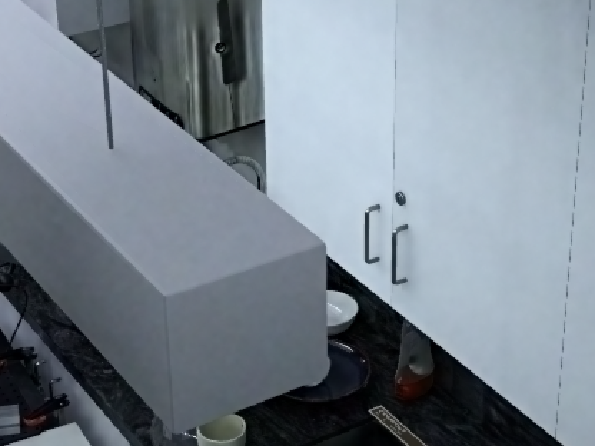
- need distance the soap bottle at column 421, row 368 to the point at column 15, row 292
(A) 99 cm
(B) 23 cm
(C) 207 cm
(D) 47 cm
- (A)
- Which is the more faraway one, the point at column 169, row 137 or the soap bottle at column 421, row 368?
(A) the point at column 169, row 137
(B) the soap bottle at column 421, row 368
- (B)
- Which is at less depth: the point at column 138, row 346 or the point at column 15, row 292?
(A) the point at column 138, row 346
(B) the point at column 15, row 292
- (A)
